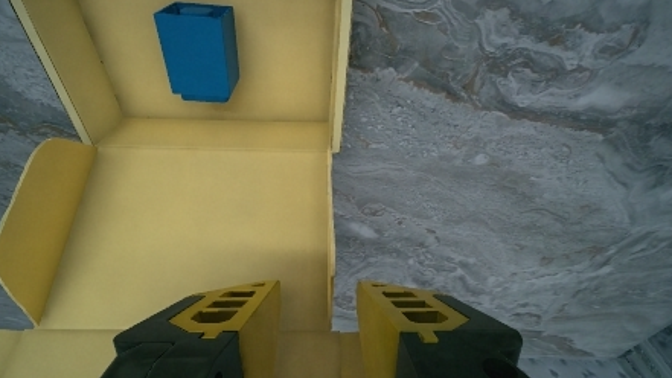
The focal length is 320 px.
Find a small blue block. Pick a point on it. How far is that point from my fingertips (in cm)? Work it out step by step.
Where the fingertips would meet: at (319, 291), depth ~ 13.2 cm
Small blue block: at (192, 64), depth ~ 16.4 cm
Forward = object depth - fingertip depth = 16.4 - 13.2 = 3.2 cm
Right of the fingertips ~ -6.6 cm
Down from the fingertips ~ -10.9 cm
Straight-line distance = sqrt(forward**2 + right**2 + down**2) = sqrt(3.2**2 + (-6.6)**2 + (-10.9)**2) = 13.1 cm
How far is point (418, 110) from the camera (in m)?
0.218
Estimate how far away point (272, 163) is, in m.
0.187
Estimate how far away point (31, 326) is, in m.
0.411
